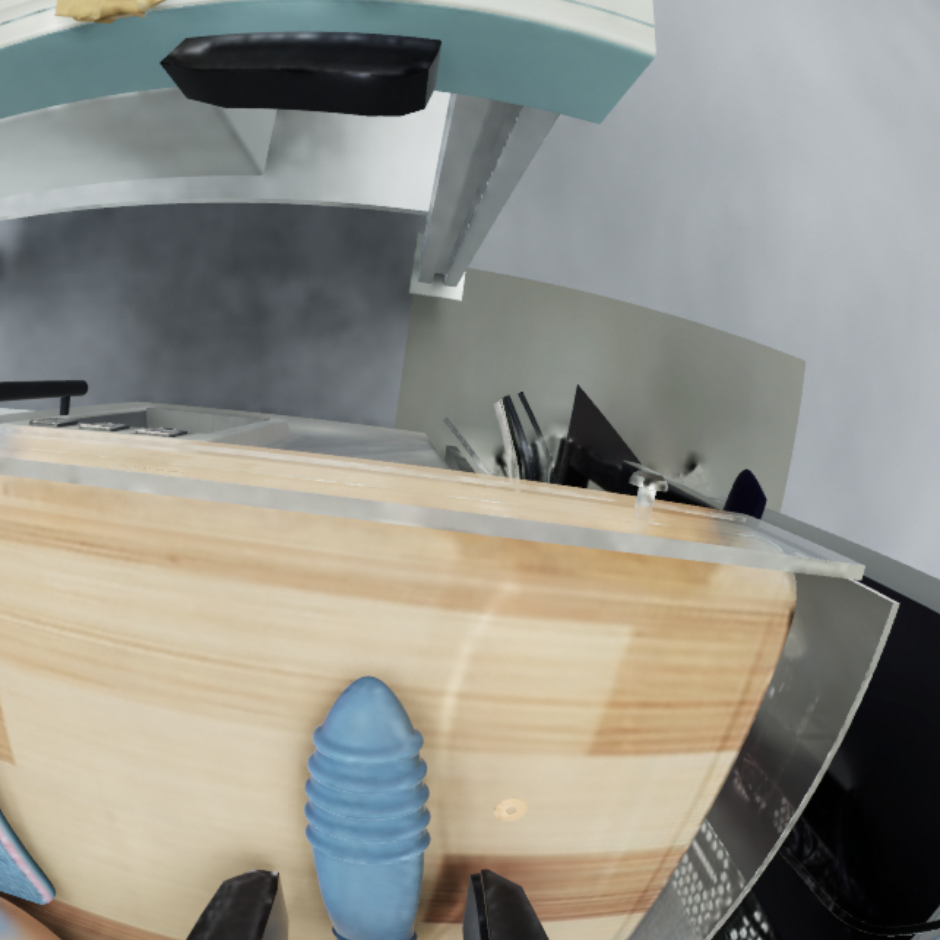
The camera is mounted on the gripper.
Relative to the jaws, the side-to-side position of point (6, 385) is 0.234 m to the left.
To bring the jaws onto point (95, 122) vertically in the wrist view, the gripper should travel 0.302 m up.
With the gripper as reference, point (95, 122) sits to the left.
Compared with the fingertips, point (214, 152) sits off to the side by 0.127 m to the left.
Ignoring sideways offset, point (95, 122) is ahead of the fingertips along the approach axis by 0.221 m.
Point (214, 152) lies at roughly 0.319 m from the camera.
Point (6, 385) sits 0.268 m from the camera.
